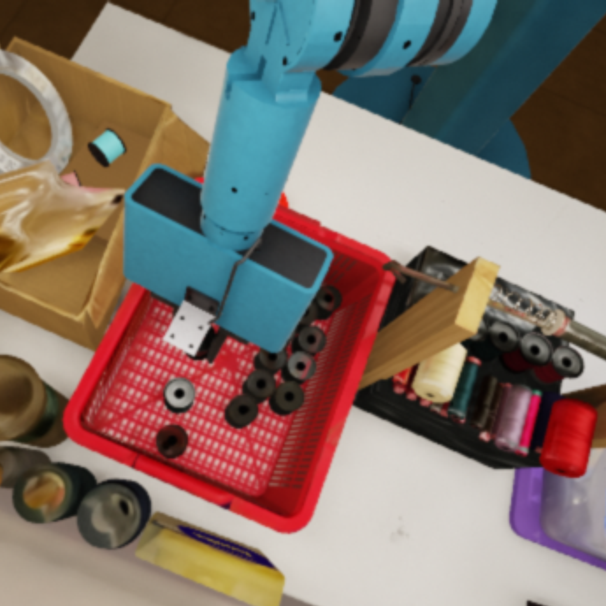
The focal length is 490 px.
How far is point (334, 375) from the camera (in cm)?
46.9
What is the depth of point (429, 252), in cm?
50.6
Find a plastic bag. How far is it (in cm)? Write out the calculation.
Location: (7, 213)
Edge pixels: (16, 168), (42, 263)
Size in the image = √((42 - 16)² + (263 - 168)²) = 98 px
Physical size ≈ 8.8 cm
Distance = focal length · physical size / size in the image = 490 · 8.8 / 98 = 44.0 cm
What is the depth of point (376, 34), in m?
0.207
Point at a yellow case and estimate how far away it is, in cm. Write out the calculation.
Location: (234, 564)
Edge pixels: (144, 530), (282, 588)
Size in the image = √((282 - 144)² + (588 - 530)²) = 150 px
Physical size ≈ 11.1 cm
Distance = focal length · physical size / size in the image = 490 · 11.1 / 150 = 36.3 cm
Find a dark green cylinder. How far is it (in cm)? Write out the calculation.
Location: (69, 489)
Edge pixels: (54, 462), (54, 521)
Size in the image = 521 - 462 = 59 px
Physical size ≈ 4.2 cm
Distance = focal length · physical size / size in the image = 490 · 4.2 / 59 = 34.9 cm
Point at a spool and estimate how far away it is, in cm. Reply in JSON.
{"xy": [329, 294], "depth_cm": 52.3}
